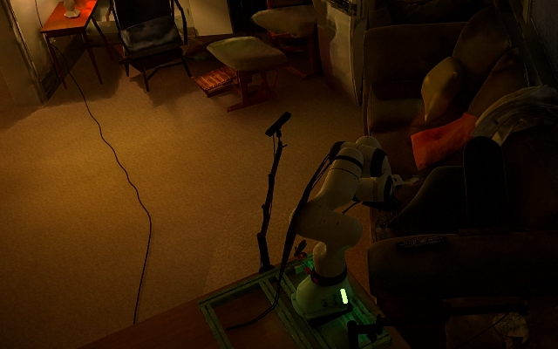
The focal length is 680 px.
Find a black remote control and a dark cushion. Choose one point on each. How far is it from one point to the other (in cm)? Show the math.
Black remote control: pixel (443, 242), depth ≈ 267.2 cm
Dark cushion: pixel (482, 169), depth ≈ 281.6 cm
Offset in the image plane ≈ 34.7 cm
Depth offset = 281.6 − 267.2 = 14.4 cm
Straight-line distance = √(offset in the image plane² + depth offset²) = √(34.7² + 14.4²) = 37.6 cm
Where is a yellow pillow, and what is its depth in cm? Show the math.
Pixel: (445, 85)
Edges: (425, 110), (455, 61)
Size in the image = √((455 − 425)² + (110 − 61)²) = 57 px
True size ≈ 32.8 cm
Distance from the camera = focal length × true size ÷ size in the image = 680 × 32.8 ÷ 57 = 391.3 cm
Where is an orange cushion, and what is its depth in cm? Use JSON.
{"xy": [433, 149], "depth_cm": 344.5}
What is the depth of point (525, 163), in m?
2.868
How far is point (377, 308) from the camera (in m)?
2.484
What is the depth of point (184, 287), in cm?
373.8
